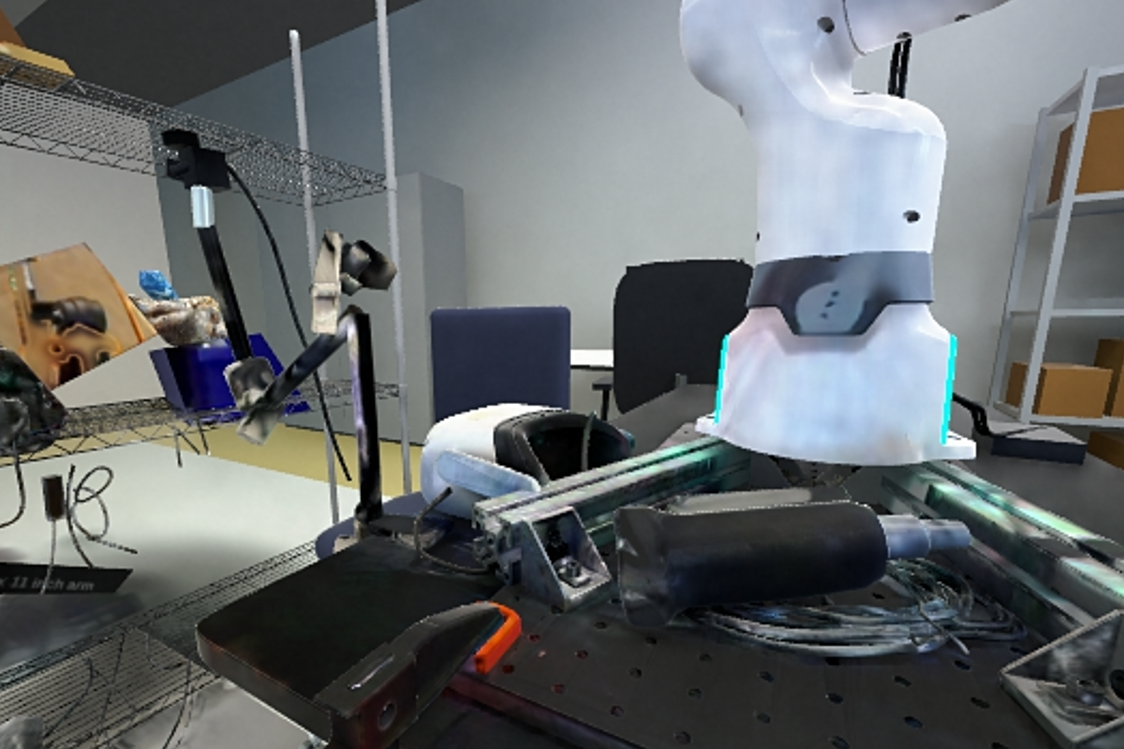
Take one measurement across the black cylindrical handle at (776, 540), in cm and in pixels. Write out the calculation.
Physical span ≈ 14.3 cm
Endpoints: (618, 570), (913, 516)
Span in the image = √((913 − 618)² + (570 − 516)²) = 300 px
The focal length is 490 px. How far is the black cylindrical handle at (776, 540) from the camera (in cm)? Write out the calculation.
Depth = focal length × physical span / span in the image = 490 × 14.3 / 300 = 23.4 cm
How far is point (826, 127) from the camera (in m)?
0.314
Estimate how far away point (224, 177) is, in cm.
41.2
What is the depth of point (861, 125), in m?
0.304
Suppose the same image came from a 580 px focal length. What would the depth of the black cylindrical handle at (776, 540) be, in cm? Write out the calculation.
Depth = focal length × physical span / span in the image = 580 × 14.3 / 300 = 27.6 cm
